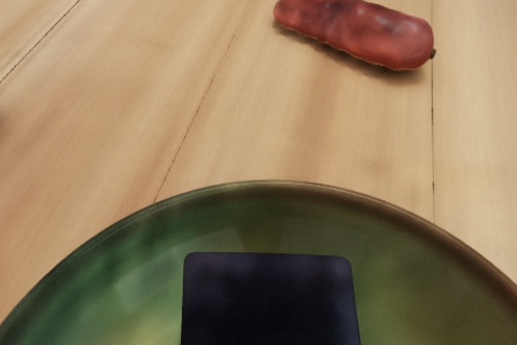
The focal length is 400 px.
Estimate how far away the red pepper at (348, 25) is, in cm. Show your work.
Real size ≈ 12.9 cm
Endpoints: (277, 2), (435, 53)
Size in pixels = sqrt((435 - 277)^2 + (53 - 2)^2) = 166 px
Depth = focal length * real size / size in pixels = 400 * 12.9 / 166 = 31.1 cm
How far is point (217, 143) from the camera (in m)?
0.265
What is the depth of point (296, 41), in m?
0.331
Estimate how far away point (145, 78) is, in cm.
30.4
